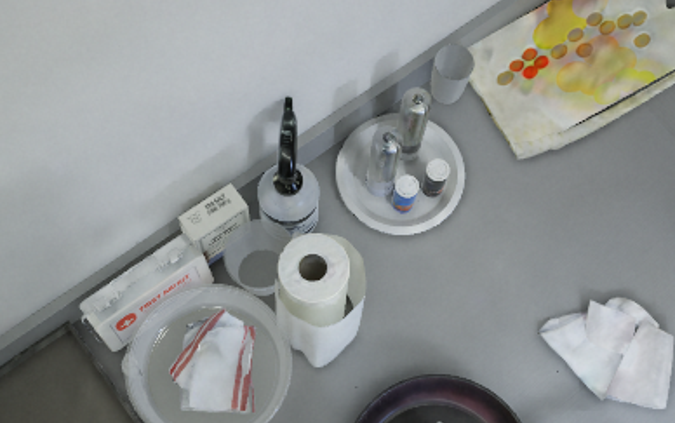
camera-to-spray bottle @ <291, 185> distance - 1.75 m
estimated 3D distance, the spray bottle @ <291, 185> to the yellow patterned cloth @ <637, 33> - 0.77 m
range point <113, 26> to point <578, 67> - 1.08 m
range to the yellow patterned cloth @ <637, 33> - 2.06 m
